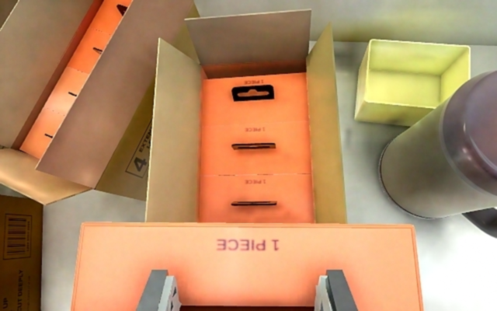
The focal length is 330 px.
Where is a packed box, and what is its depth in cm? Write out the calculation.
Location: (241, 146)
Edge pixels: (201, 149), (310, 147)
Span in pixels = sqrt((310 - 201)**2 + (149 - 147)**2) = 109 px
Physical span ~ 10.8 cm
Depth = focal length * physical span / span in pixels = 330 * 10.8 / 109 = 32.7 cm
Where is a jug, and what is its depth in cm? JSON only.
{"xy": [407, 169], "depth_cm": 38.5}
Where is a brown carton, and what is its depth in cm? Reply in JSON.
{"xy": [269, 31], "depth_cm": 29.8}
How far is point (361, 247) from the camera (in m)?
0.107
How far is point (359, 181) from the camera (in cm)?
48.7
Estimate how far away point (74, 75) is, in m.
0.371
